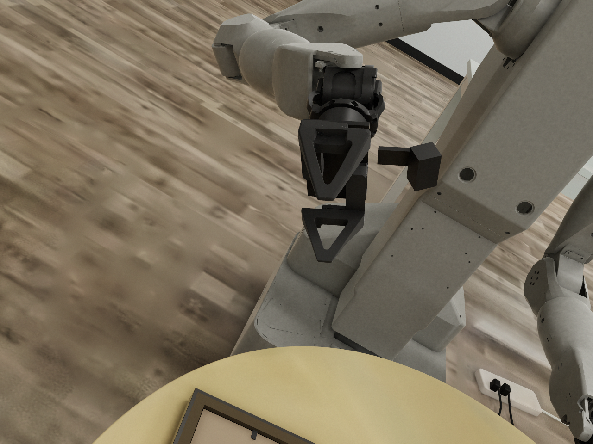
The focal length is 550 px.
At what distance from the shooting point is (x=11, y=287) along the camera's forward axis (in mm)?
1322

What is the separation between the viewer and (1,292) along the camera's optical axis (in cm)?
129.7

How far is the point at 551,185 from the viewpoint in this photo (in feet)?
3.145

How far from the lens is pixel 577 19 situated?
2.747 ft

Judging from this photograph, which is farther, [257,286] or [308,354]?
[257,286]

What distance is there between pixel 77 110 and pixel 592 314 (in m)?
1.804

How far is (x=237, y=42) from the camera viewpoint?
0.927 metres

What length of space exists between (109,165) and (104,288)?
1.890 ft

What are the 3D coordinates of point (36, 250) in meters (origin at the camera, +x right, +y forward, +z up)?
(-0.679, 1.445, -0.074)

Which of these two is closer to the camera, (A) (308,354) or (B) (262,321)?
(A) (308,354)

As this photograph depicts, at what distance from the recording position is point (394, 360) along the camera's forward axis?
1347 millimetres

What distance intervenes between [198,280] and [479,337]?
112.7cm

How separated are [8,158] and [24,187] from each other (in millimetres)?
137

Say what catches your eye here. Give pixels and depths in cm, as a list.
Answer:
- white power strip (489, 383): 184.8 cm

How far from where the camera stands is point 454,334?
1421mm

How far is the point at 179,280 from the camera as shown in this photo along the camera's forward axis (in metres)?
1.603

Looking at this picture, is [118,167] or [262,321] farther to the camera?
[118,167]

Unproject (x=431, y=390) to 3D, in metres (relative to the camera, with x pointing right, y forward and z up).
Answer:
(0.143, 0.588, -0.179)
